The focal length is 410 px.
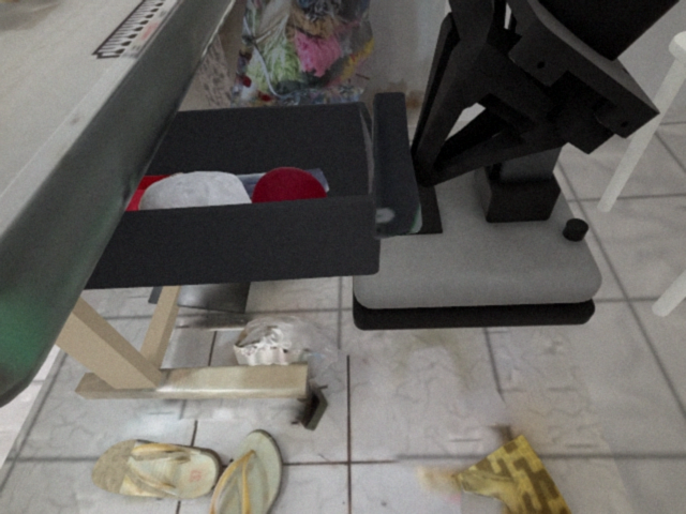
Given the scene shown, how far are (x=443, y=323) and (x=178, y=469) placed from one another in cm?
58.1

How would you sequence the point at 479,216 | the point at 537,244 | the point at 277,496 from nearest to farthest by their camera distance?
1. the point at 277,496
2. the point at 537,244
3. the point at 479,216

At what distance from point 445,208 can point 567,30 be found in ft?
2.472

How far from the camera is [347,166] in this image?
293mm

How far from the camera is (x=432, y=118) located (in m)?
0.196

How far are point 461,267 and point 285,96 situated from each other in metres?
0.547

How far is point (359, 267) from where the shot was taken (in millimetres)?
228

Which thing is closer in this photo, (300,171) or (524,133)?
(524,133)

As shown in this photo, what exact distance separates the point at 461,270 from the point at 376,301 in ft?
0.565

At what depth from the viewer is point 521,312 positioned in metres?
0.816

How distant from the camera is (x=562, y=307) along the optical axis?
0.810 meters

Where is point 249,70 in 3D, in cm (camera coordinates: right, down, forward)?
(-21.1, -42.1, 92.0)

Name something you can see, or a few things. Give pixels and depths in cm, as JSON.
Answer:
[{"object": "pale green flip flop", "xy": [242, 488], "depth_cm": 70.6}]

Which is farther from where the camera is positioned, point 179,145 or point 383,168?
point 179,145

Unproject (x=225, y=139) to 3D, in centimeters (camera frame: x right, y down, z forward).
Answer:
(-8.2, -8.2, 28.5)

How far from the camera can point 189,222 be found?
0.206m

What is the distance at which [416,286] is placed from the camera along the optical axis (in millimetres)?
779

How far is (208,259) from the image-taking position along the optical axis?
0.735 feet
